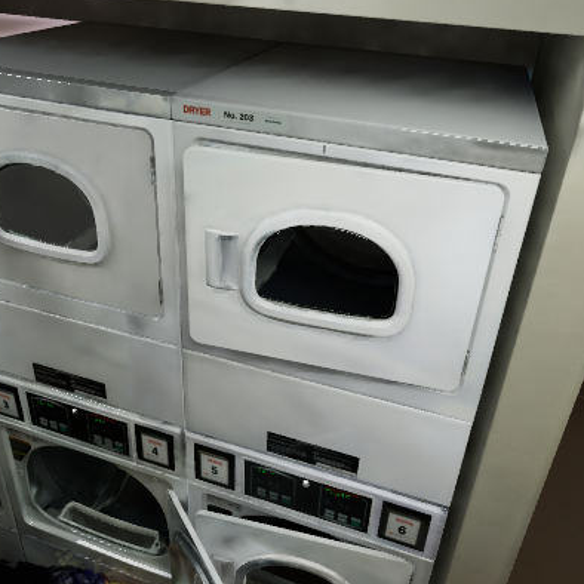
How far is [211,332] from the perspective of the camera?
4.200 ft

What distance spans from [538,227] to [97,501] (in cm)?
191.7

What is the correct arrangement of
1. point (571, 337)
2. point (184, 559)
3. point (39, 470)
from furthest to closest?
point (39, 470) → point (184, 559) → point (571, 337)

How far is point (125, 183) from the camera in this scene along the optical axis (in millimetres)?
1197

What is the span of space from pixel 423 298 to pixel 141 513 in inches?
65.56

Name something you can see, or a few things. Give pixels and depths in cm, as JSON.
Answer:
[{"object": "dryer door", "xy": [98, 200], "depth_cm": 123.4}, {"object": "blue patterned cloth", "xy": [67, 572], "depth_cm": 209.4}]

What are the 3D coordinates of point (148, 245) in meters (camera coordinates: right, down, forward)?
(-0.319, -0.107, 1.265)

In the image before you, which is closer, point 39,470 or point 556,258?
point 556,258

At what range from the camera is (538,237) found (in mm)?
1046

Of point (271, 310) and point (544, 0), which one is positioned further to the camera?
point (271, 310)

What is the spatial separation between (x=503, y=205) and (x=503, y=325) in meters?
0.411

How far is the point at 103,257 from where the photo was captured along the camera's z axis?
131.0 centimetres

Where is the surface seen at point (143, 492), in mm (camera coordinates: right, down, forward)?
(-593, 785, 2366)

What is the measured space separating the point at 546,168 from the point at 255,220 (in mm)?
573

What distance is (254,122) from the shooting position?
1032mm

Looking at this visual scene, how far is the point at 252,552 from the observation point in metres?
1.658

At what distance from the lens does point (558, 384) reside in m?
1.129

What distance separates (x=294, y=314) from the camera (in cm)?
118.8
